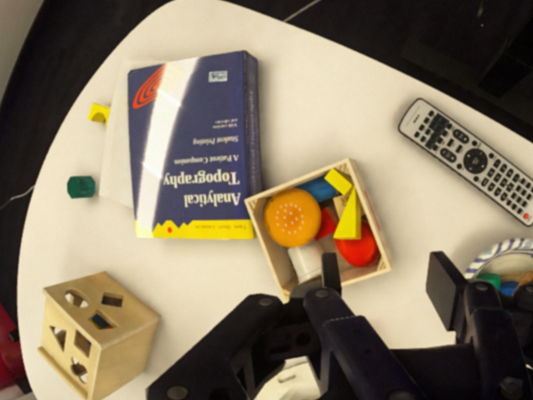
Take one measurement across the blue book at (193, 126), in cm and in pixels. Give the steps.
True span ≈ 23.9 cm
Opposite edges: (191, 58), (198, 238)
Span in pixels = √((198 − 191)² + (238 − 58)²) = 180 px
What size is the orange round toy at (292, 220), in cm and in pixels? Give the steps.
True span ≈ 6.9 cm
Opposite edges: (292, 188), (292, 247)
Span in pixels = 247 − 188 = 59 px
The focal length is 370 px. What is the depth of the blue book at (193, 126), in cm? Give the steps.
Distance from the camera = focal length × true span / span in pixels = 370 × 23.9 / 180 = 49.1 cm
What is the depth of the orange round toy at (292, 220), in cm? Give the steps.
Distance from the camera = focal length × true span / span in pixels = 370 × 6.9 / 59 = 43.3 cm
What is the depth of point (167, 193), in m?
0.47
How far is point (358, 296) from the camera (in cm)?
44.8
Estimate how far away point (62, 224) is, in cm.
59.7
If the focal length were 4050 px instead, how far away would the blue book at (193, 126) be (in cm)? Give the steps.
Distance from the camera = focal length × true span / span in pixels = 4050 × 23.9 / 180 = 537.8 cm
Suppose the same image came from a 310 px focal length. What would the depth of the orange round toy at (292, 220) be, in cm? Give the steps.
Distance from the camera = focal length × true span / span in pixels = 310 × 6.9 / 59 = 36.3 cm
